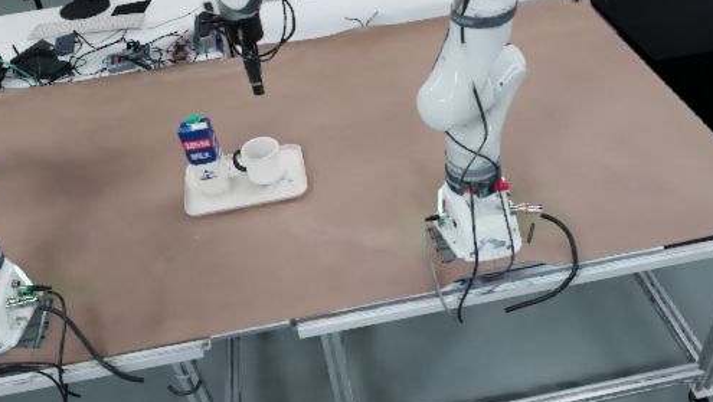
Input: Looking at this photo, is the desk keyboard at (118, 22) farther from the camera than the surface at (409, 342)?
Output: yes
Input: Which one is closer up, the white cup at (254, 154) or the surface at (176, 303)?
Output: surface at (176, 303)
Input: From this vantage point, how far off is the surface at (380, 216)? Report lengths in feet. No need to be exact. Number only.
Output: 5
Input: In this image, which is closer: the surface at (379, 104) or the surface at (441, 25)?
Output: surface at (379, 104)
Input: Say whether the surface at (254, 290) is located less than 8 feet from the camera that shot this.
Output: yes
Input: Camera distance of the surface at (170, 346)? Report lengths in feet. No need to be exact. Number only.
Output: 4
